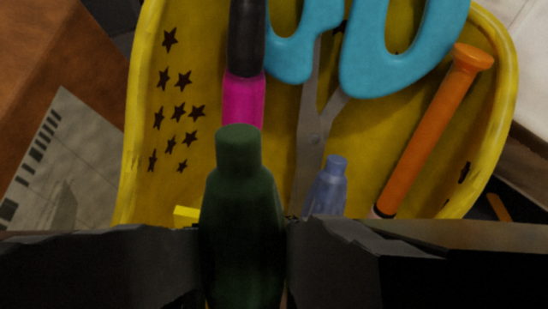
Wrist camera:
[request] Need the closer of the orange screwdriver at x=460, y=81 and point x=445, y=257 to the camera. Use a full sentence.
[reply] In the comparison between the orange screwdriver at x=460, y=81 and point x=445, y=257, the closer to the camera is point x=445, y=257.
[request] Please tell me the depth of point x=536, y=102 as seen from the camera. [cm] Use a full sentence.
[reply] From the viewpoint of this photo, point x=536, y=102 is 16.1 cm away.
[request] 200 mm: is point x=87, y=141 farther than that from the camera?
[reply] no
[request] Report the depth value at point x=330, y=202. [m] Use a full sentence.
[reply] Point x=330, y=202 sits 0.143 m from the camera.
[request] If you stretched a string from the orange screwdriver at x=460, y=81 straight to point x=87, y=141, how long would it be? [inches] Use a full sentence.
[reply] The orange screwdriver at x=460, y=81 and point x=87, y=141 are 5.4 in apart.
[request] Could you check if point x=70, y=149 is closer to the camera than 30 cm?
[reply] yes
